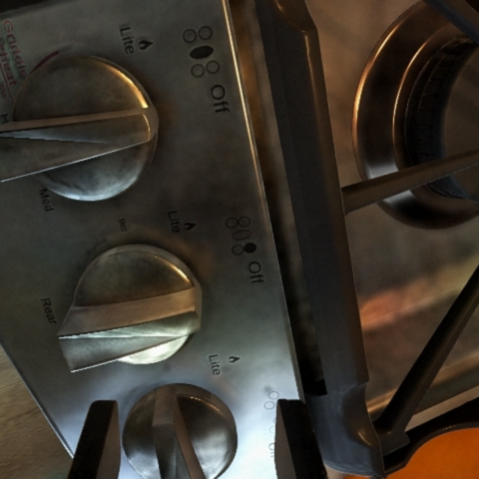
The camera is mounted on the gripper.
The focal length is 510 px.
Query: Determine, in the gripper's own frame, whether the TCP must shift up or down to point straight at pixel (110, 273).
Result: Move the gripper up.
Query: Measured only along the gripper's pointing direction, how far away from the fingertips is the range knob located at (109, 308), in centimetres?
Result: Estimated 6.3 centimetres.
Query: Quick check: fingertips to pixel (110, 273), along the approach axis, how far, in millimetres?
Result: Close to 68 millimetres.
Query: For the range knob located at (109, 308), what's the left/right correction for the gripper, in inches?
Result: Best guess: 1.4 inches left.
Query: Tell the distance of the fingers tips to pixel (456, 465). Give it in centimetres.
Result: It measures 26.3 centimetres.
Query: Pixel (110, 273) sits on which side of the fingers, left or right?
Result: Easy: left.
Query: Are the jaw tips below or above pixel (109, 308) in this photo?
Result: The jaw tips appear below pixel (109, 308) in the photo.
